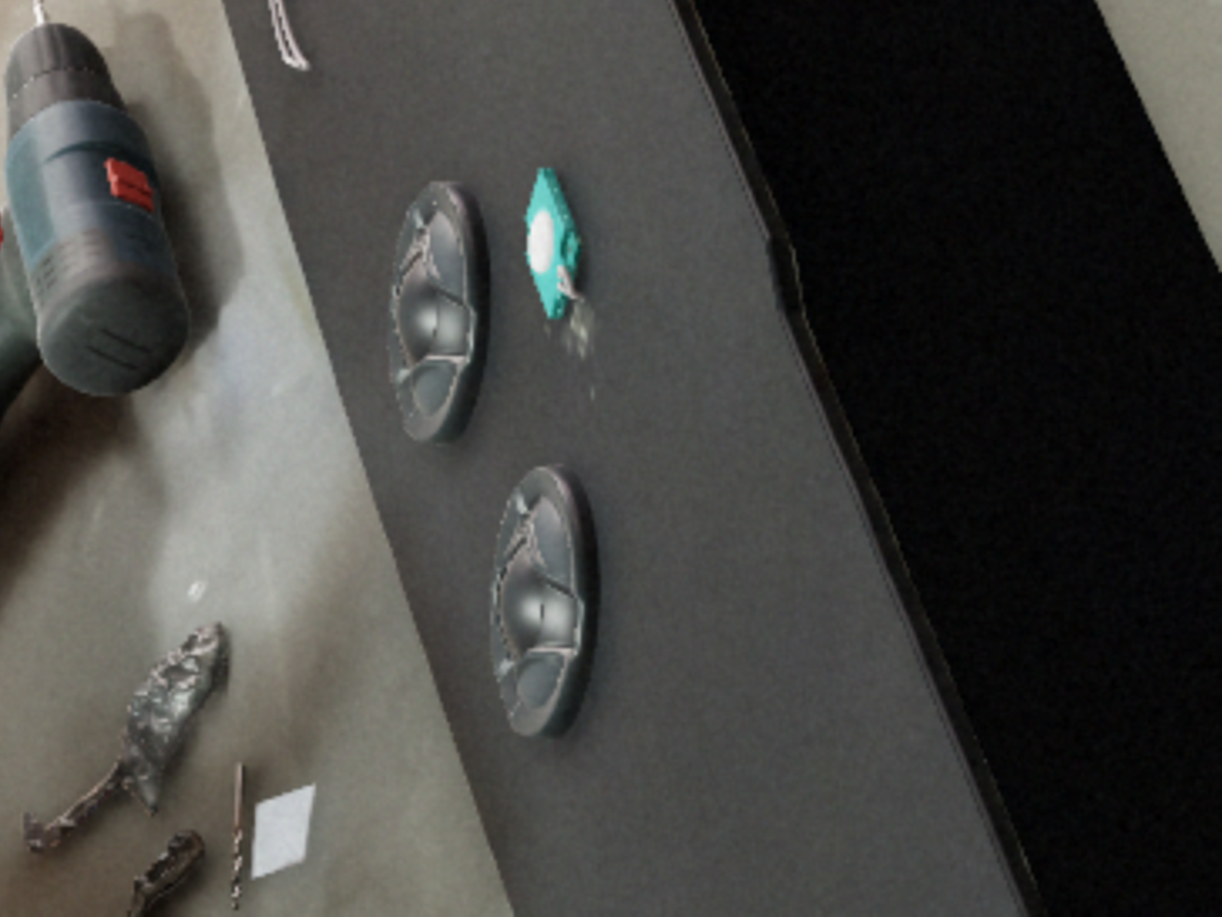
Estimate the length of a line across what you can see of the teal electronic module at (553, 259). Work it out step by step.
Actual size ~ 4.9 cm
Edges: (549, 168), (557, 318)
Size in pixels = sqrt((557 - 549)**2 + (318 - 168)**2) = 150 px
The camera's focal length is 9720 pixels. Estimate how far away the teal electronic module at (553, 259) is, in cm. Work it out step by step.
Depth = focal length * actual size / size in pixels = 9720 * 4.9 / 150 = 317.5 cm
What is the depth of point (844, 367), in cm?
282.8
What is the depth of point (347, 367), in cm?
325.3
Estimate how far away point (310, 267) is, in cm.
329.9
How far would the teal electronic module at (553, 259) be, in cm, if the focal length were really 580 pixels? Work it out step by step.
Depth = focal length * actual size / size in pixels = 580 * 4.9 / 150 = 18.9 cm
